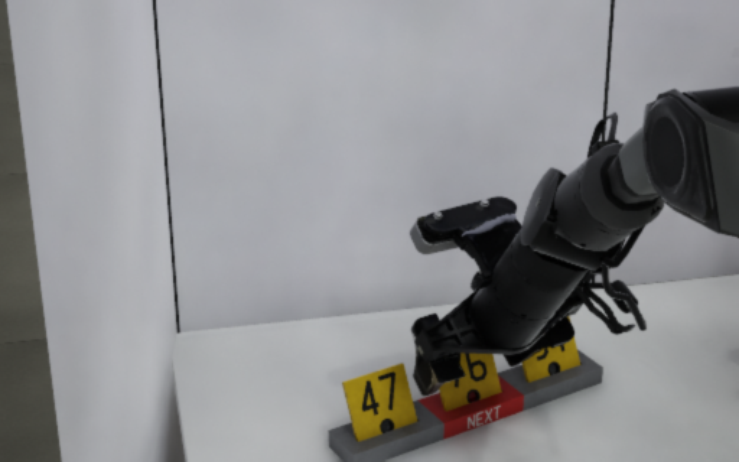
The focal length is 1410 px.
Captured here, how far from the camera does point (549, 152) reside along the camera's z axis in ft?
4.265

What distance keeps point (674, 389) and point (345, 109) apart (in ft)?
1.232

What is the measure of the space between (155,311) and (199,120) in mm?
178

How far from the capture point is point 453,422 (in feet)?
3.747

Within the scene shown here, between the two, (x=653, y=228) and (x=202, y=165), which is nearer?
(x=202, y=165)

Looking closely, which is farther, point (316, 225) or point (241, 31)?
point (316, 225)

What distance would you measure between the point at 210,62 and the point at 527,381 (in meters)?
0.382

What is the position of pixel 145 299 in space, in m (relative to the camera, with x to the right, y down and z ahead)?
(-0.173, 0.053, 1.087)

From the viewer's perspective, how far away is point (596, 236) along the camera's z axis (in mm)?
918

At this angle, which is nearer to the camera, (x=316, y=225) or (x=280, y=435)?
(x=280, y=435)

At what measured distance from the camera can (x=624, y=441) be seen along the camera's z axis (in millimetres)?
1143

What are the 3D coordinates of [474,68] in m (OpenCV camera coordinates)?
(0.093, -0.144, 1.250)

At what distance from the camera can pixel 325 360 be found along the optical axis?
125.6cm

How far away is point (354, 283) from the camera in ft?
4.325

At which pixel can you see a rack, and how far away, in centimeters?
(490,410), 115.9 centimeters

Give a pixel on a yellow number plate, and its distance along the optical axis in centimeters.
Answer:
(365,390), 112.1 centimeters

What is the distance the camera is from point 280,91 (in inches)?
48.09

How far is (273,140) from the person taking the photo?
124.0cm

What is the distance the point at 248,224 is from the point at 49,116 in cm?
54.6
